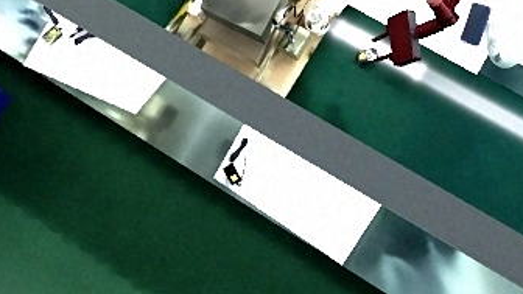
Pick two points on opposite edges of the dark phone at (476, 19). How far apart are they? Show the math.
Physical span ≈ 14.1 cm
Edges: (469, 43), (482, 4)
Span in pixels = √((482 - 469)² + (43 - 4)²) = 41 px
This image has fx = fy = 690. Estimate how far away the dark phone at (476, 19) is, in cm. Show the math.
Distance = focal length × physical span / span in pixels = 690 × 14.1 / 41 = 237.3 cm
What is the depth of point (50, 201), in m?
3.35
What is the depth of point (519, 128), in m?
2.32
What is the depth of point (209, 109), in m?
2.47
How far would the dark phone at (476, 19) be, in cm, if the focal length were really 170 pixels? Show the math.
Distance = focal length × physical span / span in pixels = 170 × 14.1 / 41 = 58.5 cm
